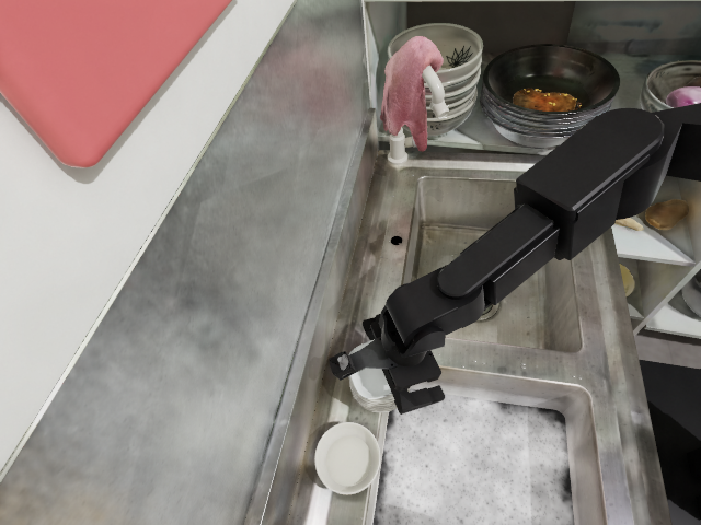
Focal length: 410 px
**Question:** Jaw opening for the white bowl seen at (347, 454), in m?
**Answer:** 0.09

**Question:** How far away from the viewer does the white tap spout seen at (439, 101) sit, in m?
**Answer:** 0.68

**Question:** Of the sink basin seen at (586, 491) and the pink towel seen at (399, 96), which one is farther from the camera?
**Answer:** pink towel

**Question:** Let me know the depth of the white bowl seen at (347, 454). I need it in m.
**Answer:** 0.60

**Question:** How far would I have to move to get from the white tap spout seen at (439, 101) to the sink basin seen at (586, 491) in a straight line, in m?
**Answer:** 0.64

